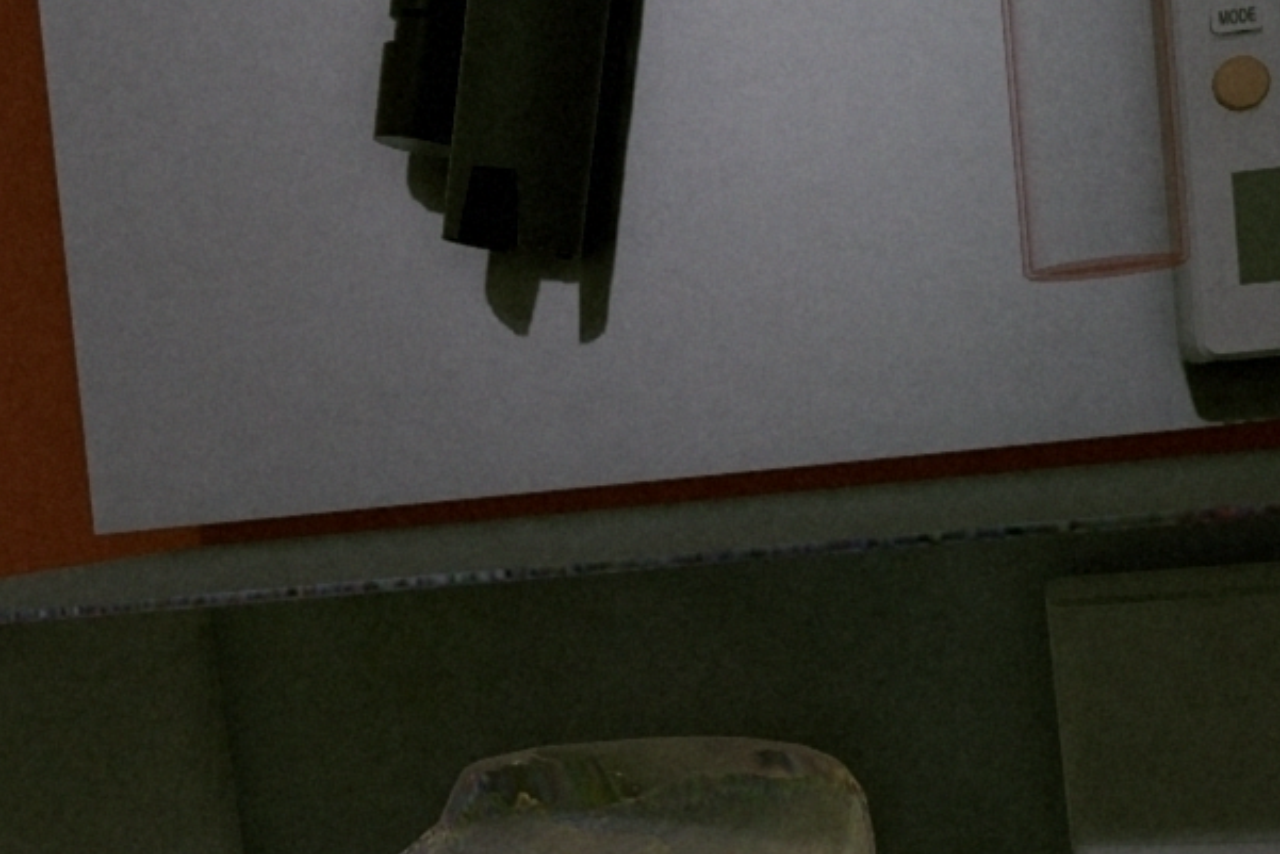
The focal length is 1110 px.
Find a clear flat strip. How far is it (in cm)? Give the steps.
Position in the image: (1095, 196)
Edge pixels: (1003, 18), (1170, 4)
Size in pixels = √((1170 − 1003)² + (18 − 4)²) = 168 px
True size ≈ 2.7 cm
Depth = focal length × true size ÷ size in pixels = 1110 × 2.7 ÷ 168 = 17.8 cm
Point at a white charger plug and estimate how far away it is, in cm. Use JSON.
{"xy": [1161, 778], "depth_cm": 20.3}
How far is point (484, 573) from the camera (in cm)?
12.5
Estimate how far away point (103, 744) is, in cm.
23.5
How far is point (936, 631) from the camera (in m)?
0.24
